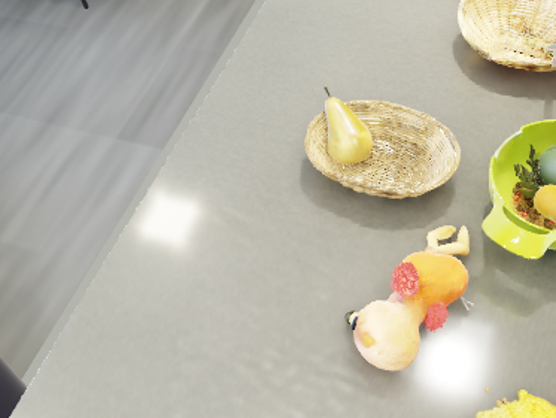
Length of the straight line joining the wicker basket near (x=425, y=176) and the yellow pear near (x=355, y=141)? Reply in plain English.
They're about 11.6 cm apart.
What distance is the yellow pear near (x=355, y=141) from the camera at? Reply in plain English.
Somewhere near 104.3 cm.
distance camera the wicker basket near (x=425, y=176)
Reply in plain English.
105.6 cm, roughly.
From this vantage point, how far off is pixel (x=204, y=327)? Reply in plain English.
Estimated at 95.8 cm.
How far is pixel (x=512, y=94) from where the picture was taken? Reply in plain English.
Roughly 114.1 cm.
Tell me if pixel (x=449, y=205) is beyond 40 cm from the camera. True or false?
True.
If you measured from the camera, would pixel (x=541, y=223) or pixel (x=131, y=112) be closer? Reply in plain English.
That would be pixel (x=541, y=223).
